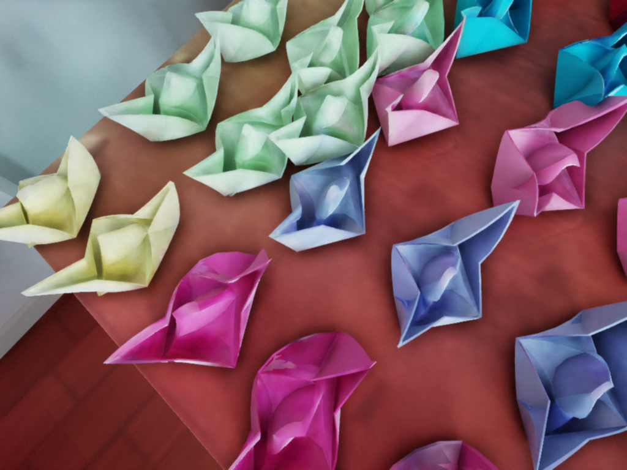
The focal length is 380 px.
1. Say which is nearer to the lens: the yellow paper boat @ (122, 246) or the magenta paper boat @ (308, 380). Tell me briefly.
The magenta paper boat is the nearer one.
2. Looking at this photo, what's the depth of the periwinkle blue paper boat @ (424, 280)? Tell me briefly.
That's 15.9 cm.
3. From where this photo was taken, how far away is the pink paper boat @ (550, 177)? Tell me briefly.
It's 16.4 cm away.
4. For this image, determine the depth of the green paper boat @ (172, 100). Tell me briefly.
The green paper boat @ (172, 100) sits about 20.5 cm away.
